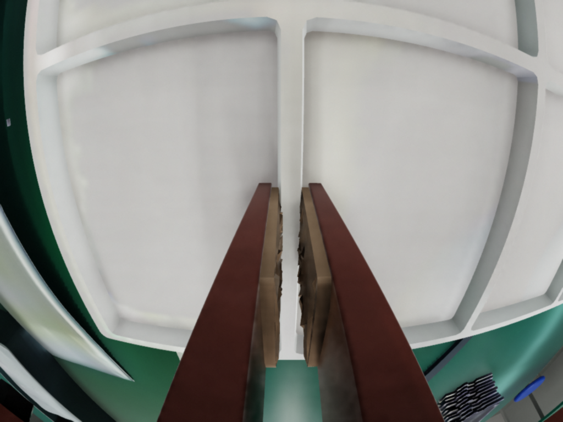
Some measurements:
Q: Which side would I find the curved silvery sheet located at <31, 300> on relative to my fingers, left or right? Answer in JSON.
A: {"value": "left"}
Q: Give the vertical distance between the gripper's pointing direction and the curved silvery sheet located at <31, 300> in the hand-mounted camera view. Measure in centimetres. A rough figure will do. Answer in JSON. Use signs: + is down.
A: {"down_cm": 7}
